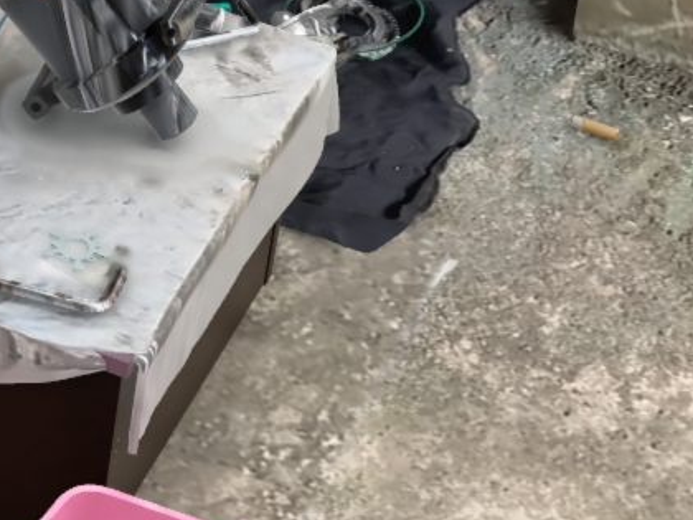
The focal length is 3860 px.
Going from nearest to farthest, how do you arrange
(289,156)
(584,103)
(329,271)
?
1. (289,156)
2. (329,271)
3. (584,103)

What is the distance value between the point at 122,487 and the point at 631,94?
0.850 metres

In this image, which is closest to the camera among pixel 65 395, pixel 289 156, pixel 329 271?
pixel 65 395

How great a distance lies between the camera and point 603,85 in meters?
3.823

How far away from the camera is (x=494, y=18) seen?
12.750 feet

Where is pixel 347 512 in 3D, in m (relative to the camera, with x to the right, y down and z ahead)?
(0.001, 0.214, 3.277)

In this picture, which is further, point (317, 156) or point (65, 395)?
point (317, 156)

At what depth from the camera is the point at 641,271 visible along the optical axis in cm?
359.6

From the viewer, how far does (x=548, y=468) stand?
335.9 centimetres

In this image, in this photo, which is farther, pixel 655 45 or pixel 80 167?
pixel 655 45

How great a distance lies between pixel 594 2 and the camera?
3.848 meters

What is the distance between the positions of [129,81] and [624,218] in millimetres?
683

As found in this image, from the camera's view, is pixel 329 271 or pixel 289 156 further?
pixel 329 271

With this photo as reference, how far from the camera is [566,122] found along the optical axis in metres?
3.764

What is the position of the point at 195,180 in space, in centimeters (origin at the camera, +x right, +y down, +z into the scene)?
(-12.5, -6.6, 320.4)

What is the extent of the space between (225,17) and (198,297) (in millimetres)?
352

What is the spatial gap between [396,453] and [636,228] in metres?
0.427

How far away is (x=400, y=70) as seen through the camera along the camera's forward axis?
3.786m

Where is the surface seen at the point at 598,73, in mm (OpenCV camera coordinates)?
(250, -185, 3837)

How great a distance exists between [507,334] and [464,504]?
240mm

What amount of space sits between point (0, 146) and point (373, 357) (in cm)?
43.3

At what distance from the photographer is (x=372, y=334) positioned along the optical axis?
346.8 cm

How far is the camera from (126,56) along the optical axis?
3134 millimetres
